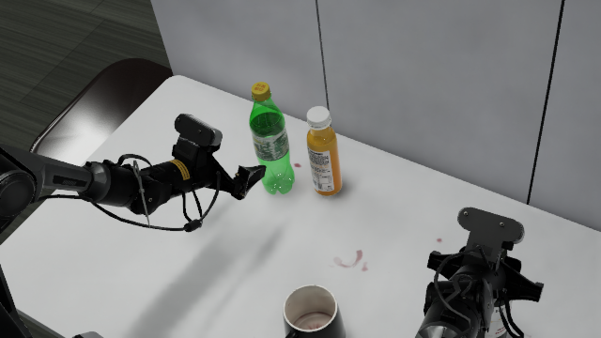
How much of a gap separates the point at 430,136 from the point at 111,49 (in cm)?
188.6

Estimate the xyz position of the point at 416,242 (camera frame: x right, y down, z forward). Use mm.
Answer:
(197, 126, 1374)

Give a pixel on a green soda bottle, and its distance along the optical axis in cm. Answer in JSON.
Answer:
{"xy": [272, 129], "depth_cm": 134.5}

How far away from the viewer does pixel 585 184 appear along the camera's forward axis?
50.97 inches

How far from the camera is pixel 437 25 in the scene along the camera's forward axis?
122.9cm

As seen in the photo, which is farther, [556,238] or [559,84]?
[556,238]

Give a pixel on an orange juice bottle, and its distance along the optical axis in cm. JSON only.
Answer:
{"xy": [330, 168], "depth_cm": 140.3}

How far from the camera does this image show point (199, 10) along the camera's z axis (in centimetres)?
154.0

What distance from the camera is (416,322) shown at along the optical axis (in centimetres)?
127.4

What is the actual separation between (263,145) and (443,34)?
13.95 inches

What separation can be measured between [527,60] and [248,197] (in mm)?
566

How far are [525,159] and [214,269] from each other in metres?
0.55

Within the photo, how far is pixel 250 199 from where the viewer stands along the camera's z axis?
1.48 meters

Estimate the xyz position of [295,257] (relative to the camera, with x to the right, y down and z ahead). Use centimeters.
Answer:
(-0.9, 15.2, 138.3)

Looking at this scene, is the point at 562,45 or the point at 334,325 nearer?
the point at 562,45

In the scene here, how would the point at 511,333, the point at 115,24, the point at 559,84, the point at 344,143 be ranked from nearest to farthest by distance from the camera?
the point at 511,333, the point at 559,84, the point at 344,143, the point at 115,24

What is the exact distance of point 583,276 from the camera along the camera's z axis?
1294 mm

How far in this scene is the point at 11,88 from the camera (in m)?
2.93

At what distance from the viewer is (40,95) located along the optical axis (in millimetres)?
2886
